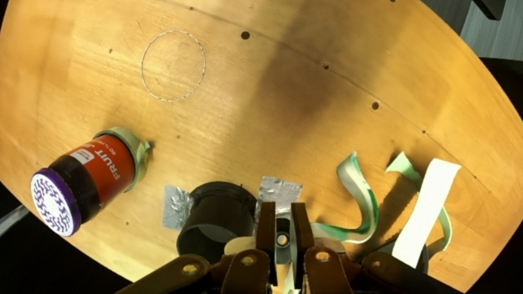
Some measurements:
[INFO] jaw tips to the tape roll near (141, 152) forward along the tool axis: 13.6 centimetres
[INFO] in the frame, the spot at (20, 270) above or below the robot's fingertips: below
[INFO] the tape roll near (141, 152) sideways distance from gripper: left 16.0 centimetres
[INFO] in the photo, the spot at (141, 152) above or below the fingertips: above
